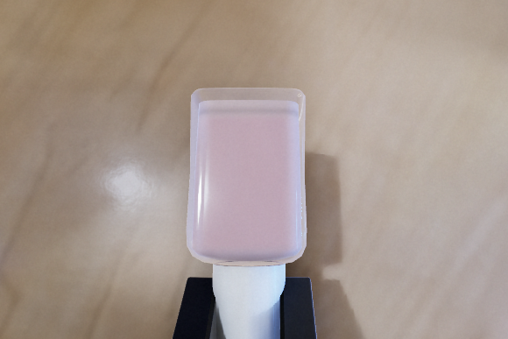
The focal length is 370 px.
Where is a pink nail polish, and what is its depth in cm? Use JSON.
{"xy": [233, 154], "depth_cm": 8.3}
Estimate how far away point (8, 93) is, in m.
0.13
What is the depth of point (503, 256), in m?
0.12
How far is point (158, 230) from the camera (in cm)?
12.5
